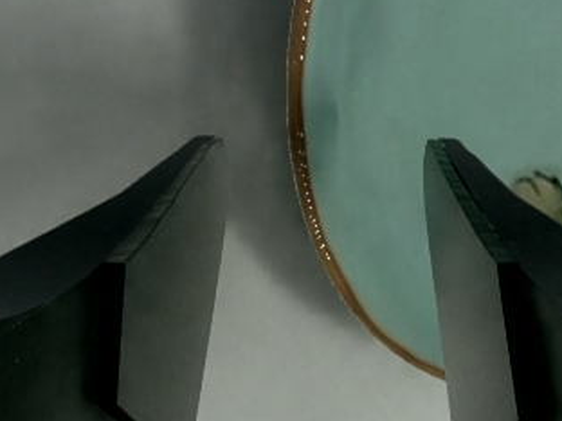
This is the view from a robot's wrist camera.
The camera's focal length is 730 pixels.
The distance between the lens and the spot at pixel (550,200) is 21 cm.
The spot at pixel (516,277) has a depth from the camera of 8 cm.
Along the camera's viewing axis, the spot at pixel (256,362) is 20 cm out.
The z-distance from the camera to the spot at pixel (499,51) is 18 cm.
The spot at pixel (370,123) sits 17 cm from the camera.
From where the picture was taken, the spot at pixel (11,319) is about 7 cm away.
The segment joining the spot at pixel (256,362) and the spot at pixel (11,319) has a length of 14 cm.
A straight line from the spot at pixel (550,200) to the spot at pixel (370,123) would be 7 cm long.
